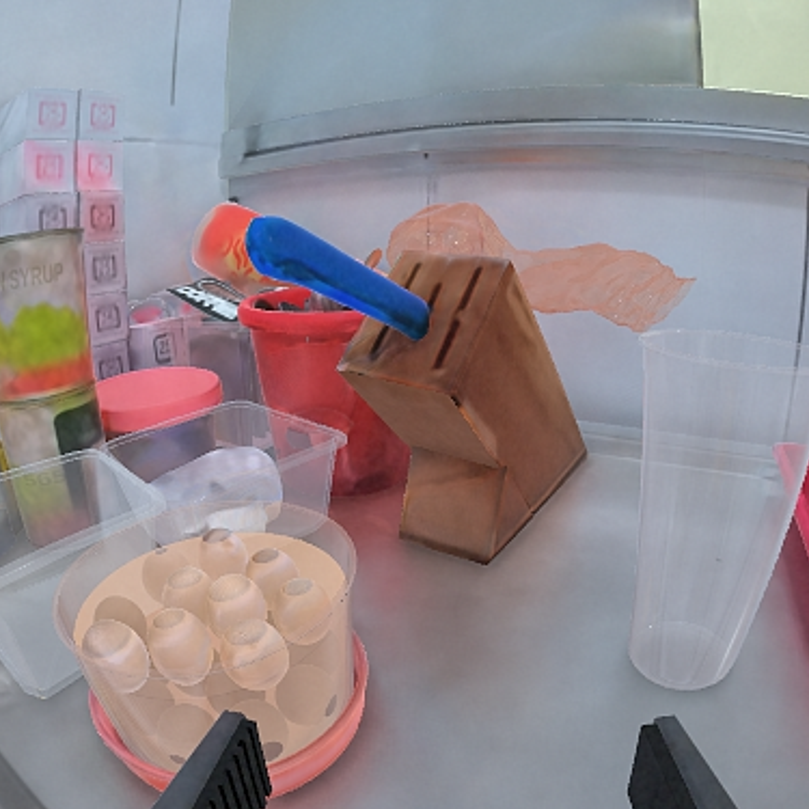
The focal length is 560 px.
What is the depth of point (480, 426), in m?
0.301
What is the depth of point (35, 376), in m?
0.291
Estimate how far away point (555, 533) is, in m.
0.384
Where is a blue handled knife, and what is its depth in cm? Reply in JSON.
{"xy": [313, 259], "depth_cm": 21.8}
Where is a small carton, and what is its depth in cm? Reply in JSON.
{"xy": [35, 117], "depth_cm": 34.9}
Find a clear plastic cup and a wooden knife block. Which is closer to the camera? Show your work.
Clear plastic cup: pixel (732, 404), depth ≈ 18.0 cm
Wooden knife block: pixel (501, 387), depth ≈ 31.7 cm
Depths: 18.0 < 31.7
Answer: clear plastic cup
